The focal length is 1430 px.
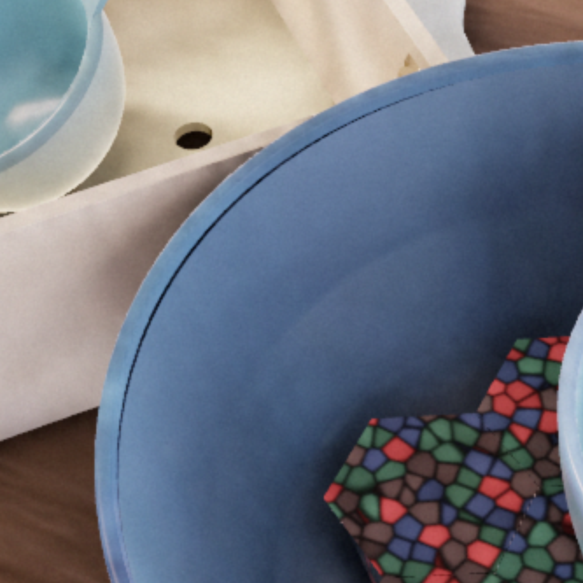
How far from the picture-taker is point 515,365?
29.4 cm

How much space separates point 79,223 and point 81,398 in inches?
2.07

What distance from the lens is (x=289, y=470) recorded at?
11.21 inches

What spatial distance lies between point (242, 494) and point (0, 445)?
6.6 cm

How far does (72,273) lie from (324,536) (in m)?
0.072

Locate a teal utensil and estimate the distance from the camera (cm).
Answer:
(46, 60), 35.7 cm

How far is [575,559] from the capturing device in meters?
0.264

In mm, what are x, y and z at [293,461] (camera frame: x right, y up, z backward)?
(0, -34, -286)

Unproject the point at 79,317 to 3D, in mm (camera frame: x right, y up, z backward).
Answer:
(-43, -5, -289)

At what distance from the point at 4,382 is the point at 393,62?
0.106 m

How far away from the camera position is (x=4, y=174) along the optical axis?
12.30 inches

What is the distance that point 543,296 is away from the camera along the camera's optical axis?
0.998 ft

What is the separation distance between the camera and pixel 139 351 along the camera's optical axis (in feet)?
0.810

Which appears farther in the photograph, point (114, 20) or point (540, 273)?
point (114, 20)

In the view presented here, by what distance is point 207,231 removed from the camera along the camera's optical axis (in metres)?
0.262

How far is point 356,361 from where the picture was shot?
0.295 meters
